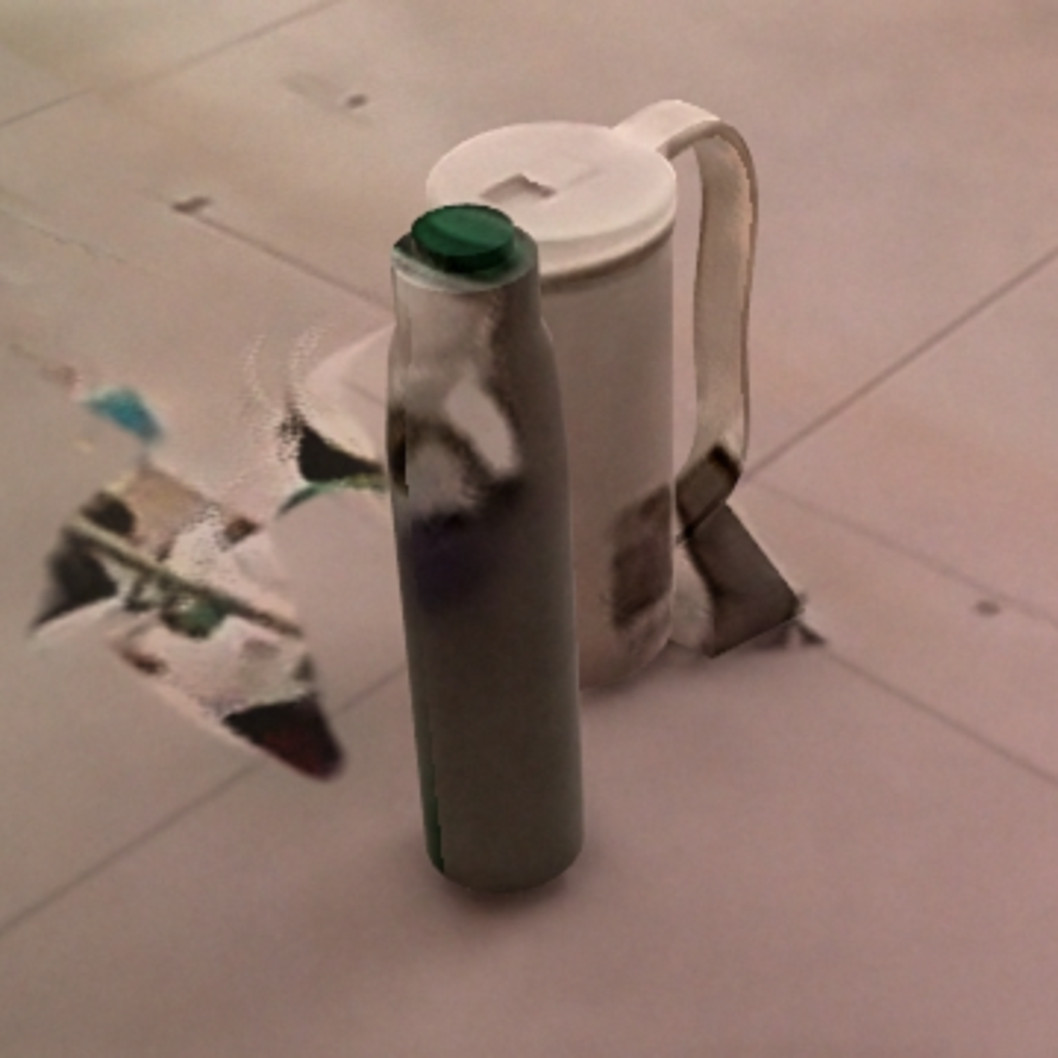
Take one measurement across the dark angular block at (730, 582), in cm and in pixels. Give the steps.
Actual size ≈ 5.8 cm
Edge pixels: (673, 626), (766, 556)
Size in the image = √((766 - 673)² + (626 - 556)²) = 116 px
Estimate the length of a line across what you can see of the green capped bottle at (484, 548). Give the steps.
Actual size ≈ 6.6 cm
Edge pixels: (396, 557), (573, 540)
Size in the image = √((573 - 396)² + (557 - 540)²) = 178 px
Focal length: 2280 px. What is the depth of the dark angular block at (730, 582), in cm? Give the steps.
Distance = focal length · actual size / size in the image = 2280 · 5.8 / 116 = 114.0 cm
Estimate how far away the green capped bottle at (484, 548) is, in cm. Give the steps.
Distance = focal length · actual size / size in the image = 2280 · 6.6 / 178 = 84.5 cm
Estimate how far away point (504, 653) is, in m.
0.87
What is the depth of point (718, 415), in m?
1.10
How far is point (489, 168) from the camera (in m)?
0.94
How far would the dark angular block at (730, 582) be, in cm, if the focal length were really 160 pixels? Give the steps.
Distance = focal length · actual size / size in the image = 160 · 5.8 / 116 = 8.0 cm
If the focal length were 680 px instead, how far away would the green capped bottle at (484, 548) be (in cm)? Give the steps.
Distance = focal length · actual size / size in the image = 680 · 6.6 / 178 = 25.2 cm
